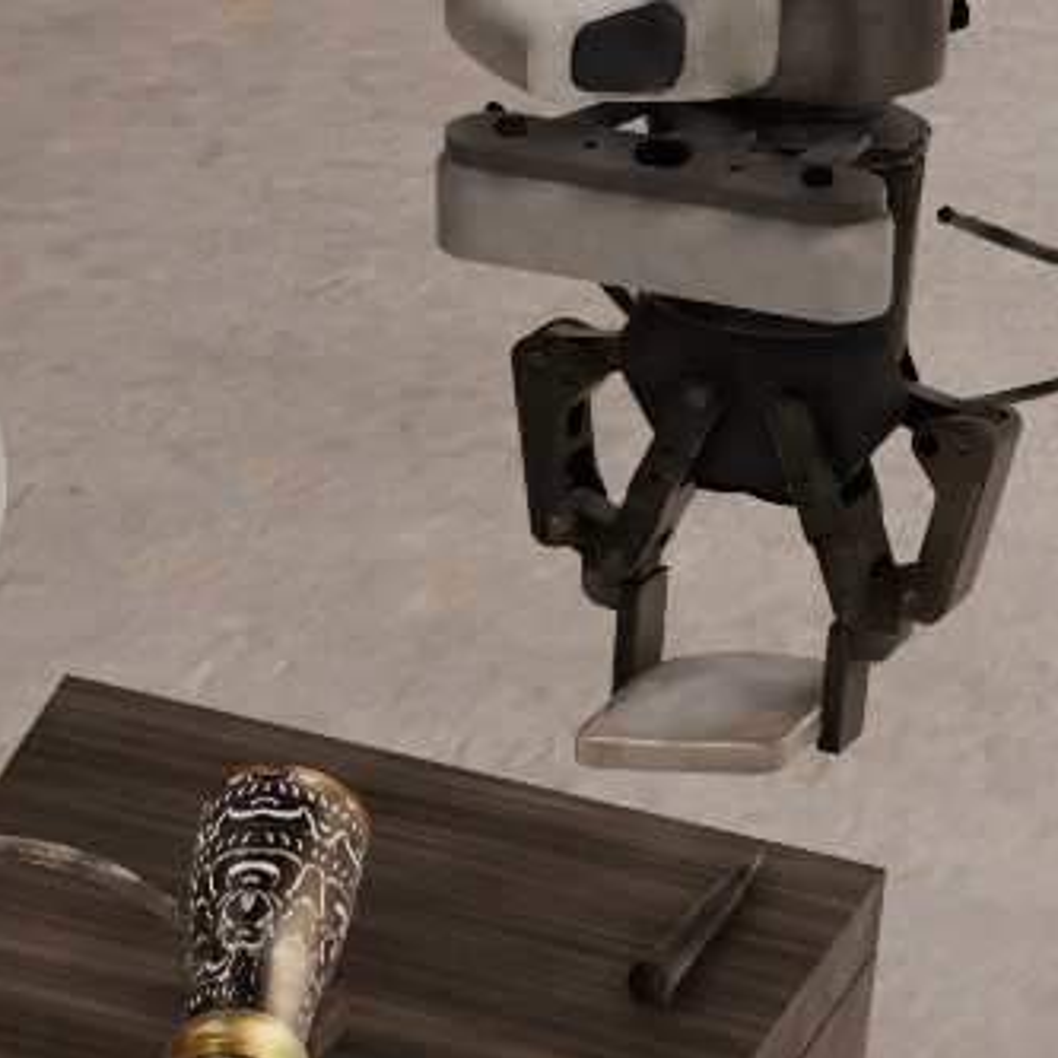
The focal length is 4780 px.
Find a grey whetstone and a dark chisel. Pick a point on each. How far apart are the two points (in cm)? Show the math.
Grey whetstone: pixel (668, 725), depth: about 129.8 cm
Dark chisel: pixel (646, 986), depth: about 134.0 cm
Offset across the image: about 7.3 cm
Depth offset = 134.0 - 129.8 = 4.2 cm
Distance = sqrt(offset across the image^2 + depth offset^2) = sqrt(7.3^2 + 4.2^2) = 8.4 cm
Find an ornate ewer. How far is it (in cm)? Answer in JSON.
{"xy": [239, 938], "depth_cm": 125.2}
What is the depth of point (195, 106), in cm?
308.1
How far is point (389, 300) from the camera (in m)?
2.787
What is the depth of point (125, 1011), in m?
1.306
